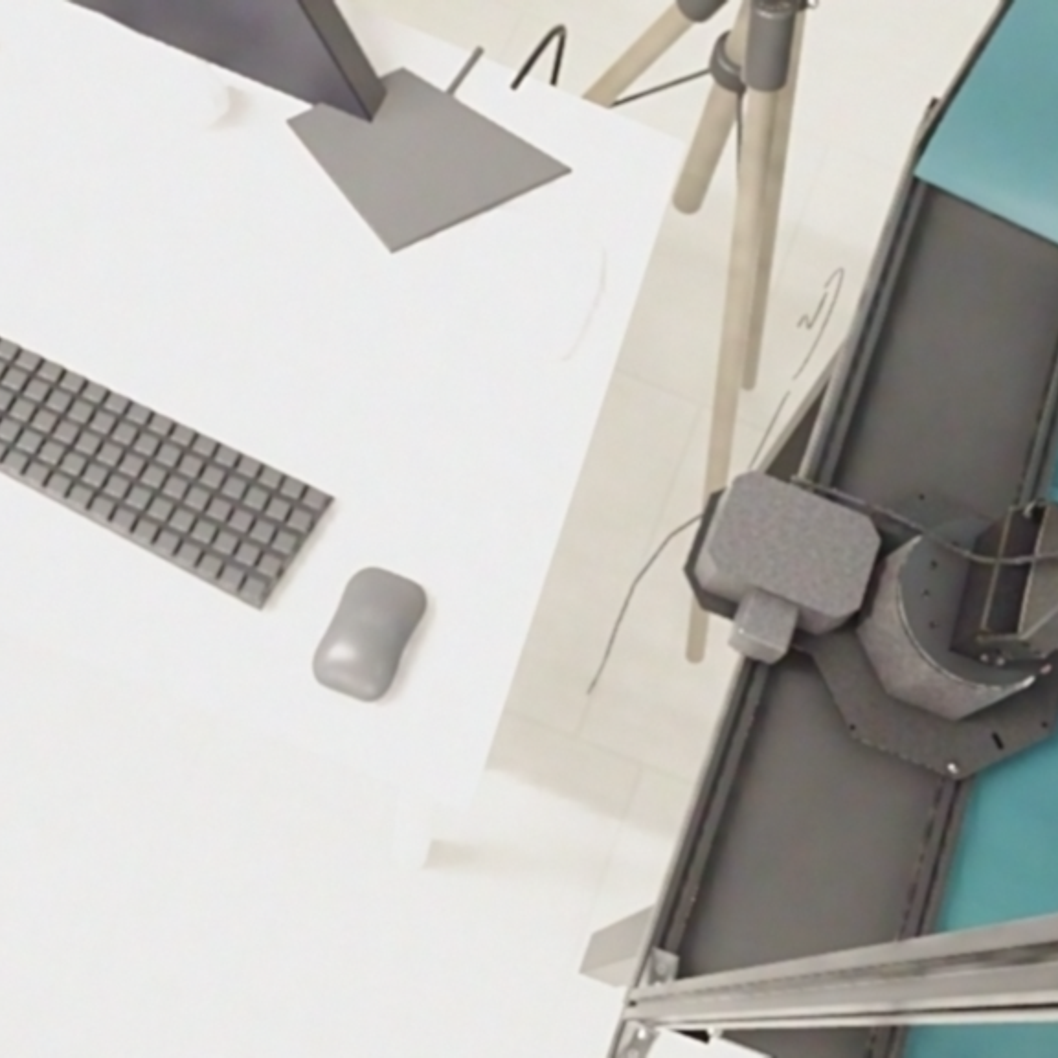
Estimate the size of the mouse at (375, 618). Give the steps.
Physical size ≈ 9.6 cm
Edges: (341, 694), (396, 573)
Size in pixels = √((396 − 341)² + (694 − 573)²) = 133 px
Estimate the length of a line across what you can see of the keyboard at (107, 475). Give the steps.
Physical size ≈ 9.2 cm
Edges: (86, 519), (144, 404)
Size in pixels = √((144 − 86)² + (519 − 404)²) = 129 px
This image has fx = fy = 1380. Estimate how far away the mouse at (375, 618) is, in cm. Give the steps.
Distance = focal length × physical size ÷ size in pixels = 1380 × 9.6 ÷ 133 = 99.6 cm
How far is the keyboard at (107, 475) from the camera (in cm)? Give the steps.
Distance = focal length × physical size ÷ size in pixels = 1380 × 9.2 ÷ 129 = 98.4 cm
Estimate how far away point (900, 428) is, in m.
1.108
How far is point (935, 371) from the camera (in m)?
1.132
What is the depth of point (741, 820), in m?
0.975
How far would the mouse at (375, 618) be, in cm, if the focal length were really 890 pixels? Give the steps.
Distance = focal length × physical size ÷ size in pixels = 890 × 9.6 ÷ 133 = 64.2 cm
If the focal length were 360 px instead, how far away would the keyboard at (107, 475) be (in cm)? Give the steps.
Distance = focal length × physical size ÷ size in pixels = 360 × 9.2 ÷ 129 = 25.7 cm
